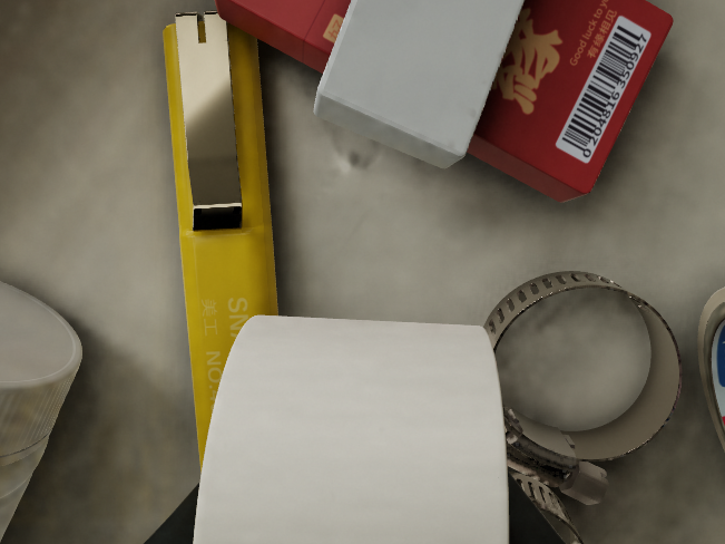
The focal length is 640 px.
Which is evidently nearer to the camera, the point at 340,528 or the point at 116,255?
the point at 340,528

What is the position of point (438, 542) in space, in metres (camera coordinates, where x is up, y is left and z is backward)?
(-0.026, -0.007, -0.060)

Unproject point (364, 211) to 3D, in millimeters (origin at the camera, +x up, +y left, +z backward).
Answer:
(12, 0, -125)

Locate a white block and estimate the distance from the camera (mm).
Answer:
(418, 62), 93 mm

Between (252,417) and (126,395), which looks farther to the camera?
(126,395)

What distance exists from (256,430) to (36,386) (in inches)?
2.24

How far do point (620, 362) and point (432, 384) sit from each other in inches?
3.01

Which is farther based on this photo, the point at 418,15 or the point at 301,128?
the point at 301,128

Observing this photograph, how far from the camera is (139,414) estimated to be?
5.28 inches

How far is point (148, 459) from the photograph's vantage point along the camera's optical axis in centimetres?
13.6

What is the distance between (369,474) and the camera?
0.063m

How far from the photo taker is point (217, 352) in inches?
4.68

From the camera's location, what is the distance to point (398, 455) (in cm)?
6.3

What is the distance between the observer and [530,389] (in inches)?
5.18

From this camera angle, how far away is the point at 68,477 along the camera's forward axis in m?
0.138

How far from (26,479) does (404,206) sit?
0.088 meters

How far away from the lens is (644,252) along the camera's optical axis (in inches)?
4.96

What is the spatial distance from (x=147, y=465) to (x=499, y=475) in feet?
0.320

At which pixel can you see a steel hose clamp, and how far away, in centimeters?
(565, 463), 12.1 centimeters
